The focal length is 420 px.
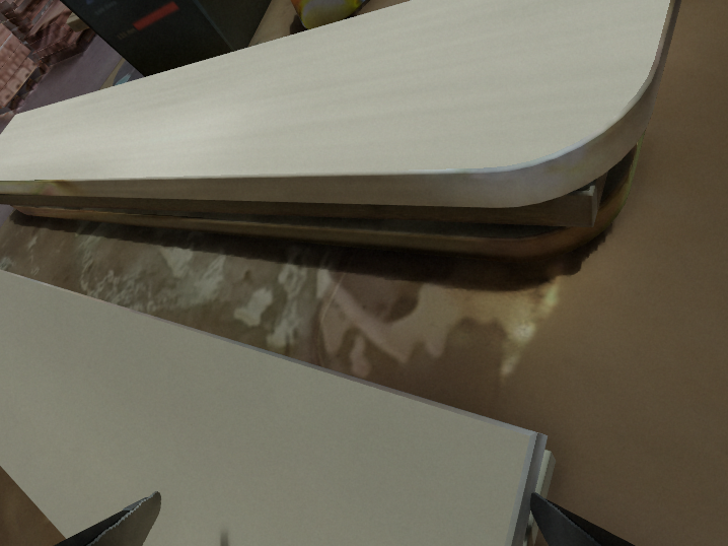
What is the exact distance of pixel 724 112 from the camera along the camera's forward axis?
6.81 inches

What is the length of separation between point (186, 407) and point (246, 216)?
0.131 metres

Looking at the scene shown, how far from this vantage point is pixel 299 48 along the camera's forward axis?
0.233 meters

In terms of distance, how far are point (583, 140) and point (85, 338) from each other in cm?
22.3

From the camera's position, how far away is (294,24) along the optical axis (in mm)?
396

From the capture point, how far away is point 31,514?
0.230 m

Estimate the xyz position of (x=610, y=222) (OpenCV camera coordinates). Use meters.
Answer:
(0.094, -0.018, 0.169)

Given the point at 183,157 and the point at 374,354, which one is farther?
the point at 183,157

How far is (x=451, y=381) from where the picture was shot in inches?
6.40

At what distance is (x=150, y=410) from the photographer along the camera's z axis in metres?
0.157

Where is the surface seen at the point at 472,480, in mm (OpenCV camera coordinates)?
(25, 48, 93)

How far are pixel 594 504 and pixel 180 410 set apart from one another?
141mm

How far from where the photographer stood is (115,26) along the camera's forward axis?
1.344 ft

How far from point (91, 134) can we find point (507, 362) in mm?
341

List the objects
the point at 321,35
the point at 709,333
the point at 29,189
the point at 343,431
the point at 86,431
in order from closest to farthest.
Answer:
1. the point at 343,431
2. the point at 709,333
3. the point at 86,431
4. the point at 321,35
5. the point at 29,189

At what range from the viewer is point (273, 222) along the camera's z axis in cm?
23.7

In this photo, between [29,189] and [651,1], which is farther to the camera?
[29,189]
